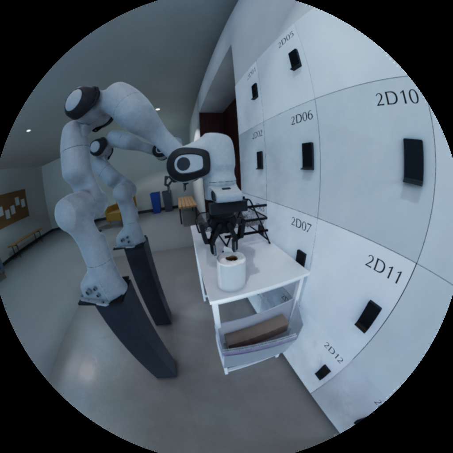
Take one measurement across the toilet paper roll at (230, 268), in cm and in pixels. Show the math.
Physical size ≈ 9.1 cm
Edges: (217, 268), (245, 268)
Size in pixels = 245 − 217 = 28 px
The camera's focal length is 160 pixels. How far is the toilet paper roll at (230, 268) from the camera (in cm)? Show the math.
Distance from the camera = focal length × physical size / size in pixels = 160 × 9.1 / 28 = 52.0 cm
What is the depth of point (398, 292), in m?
0.22
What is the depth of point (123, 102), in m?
0.27
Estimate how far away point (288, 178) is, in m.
0.65
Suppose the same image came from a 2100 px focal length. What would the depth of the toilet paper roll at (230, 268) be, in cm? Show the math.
Distance from the camera = focal length × physical size / size in pixels = 2100 × 9.1 / 28 = 682.5 cm
